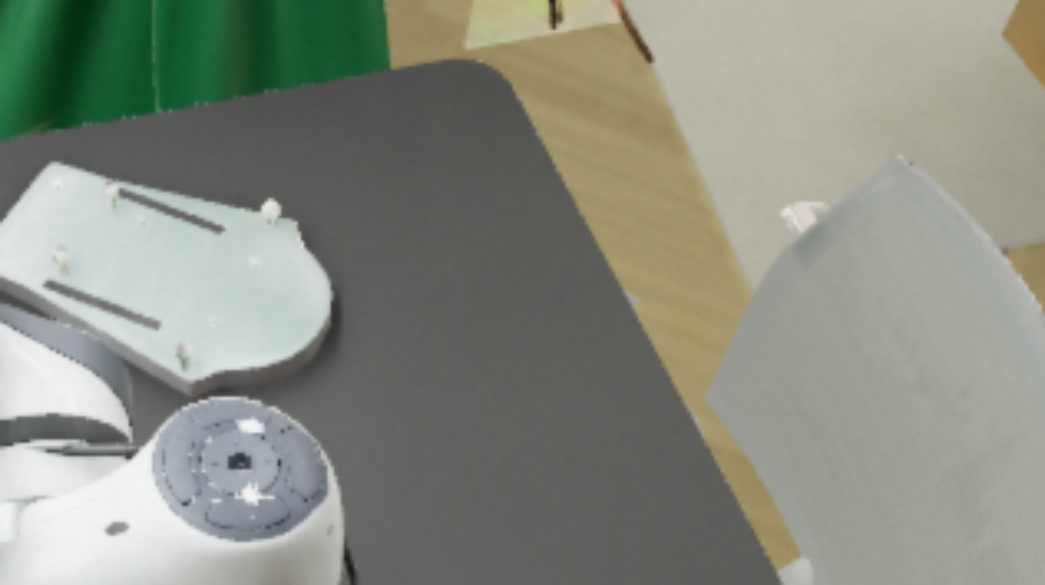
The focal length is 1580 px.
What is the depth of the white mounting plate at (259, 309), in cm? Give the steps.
Real span ≈ 28.2 cm
Edge pixels: (30, 187), (317, 346)
Apparent span = sqrt((317 - 30)^2 + (346 - 187)^2) = 328 px
Depth = focal length * real span / apparent span = 1580 * 28.2 / 328 = 135.8 cm
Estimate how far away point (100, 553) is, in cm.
62.5
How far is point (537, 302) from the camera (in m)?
1.345
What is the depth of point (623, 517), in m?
1.235
